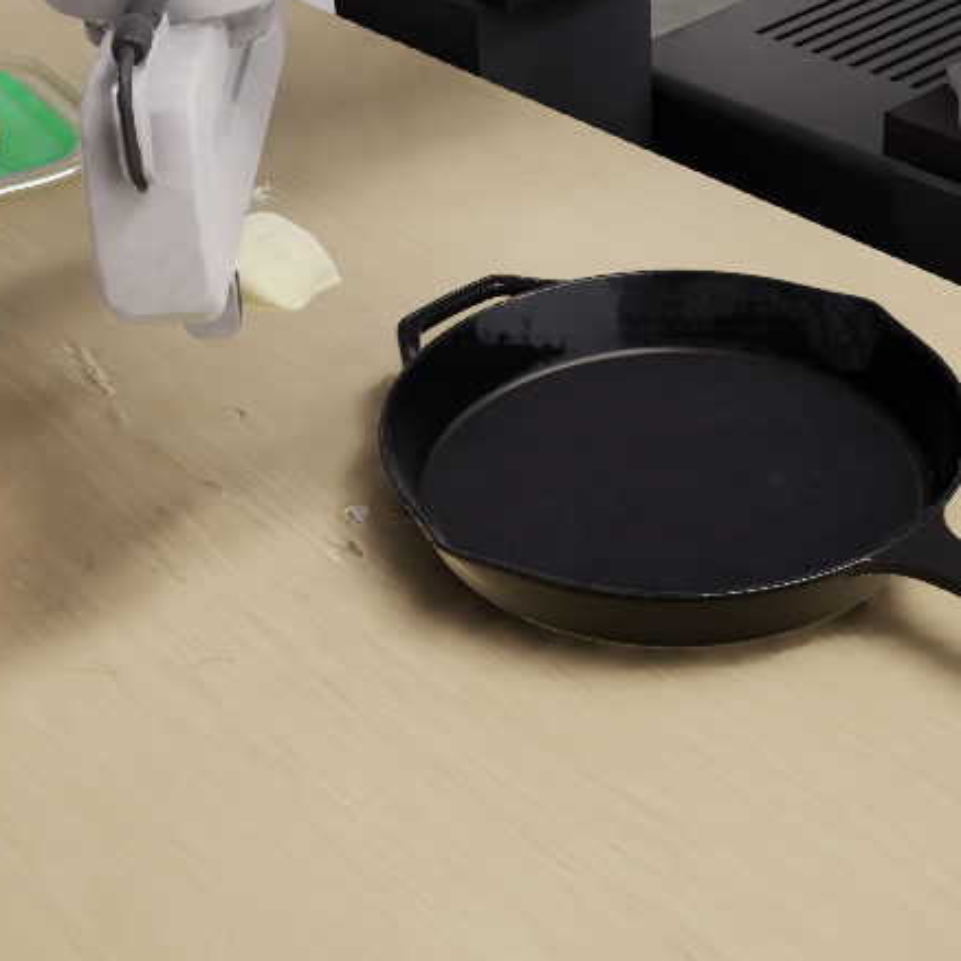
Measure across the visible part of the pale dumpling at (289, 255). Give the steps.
Real size ≈ 3.1 cm
Edges: (281, 311), (294, 224)
Apparent size = √((294 − 281)² + (311 − 224)²) = 88 px
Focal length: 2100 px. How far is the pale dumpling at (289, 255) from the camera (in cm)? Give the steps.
Distance from the camera = focal length × real size ÷ apparent size = 2100 × 3.1 ÷ 88 = 74.0 cm
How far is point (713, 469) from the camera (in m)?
0.78
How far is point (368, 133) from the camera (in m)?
1.07
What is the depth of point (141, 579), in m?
0.76
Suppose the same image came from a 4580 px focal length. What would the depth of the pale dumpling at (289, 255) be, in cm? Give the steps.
Distance from the camera = focal length × real size ÷ apparent size = 4580 × 3.1 ÷ 88 = 161.3 cm
